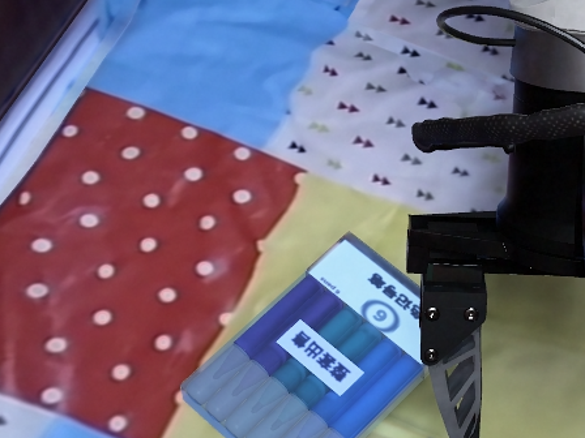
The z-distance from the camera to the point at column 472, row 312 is 534 millimetres.
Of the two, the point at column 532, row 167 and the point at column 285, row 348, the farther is the point at column 285, row 348.
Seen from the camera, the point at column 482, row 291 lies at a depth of 533 millimetres.
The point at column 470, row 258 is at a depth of 539 millimetres.
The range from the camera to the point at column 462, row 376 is 559 millimetres.
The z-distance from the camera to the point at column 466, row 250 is 529 millimetres.
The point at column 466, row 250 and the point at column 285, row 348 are 280 millimetres apart.
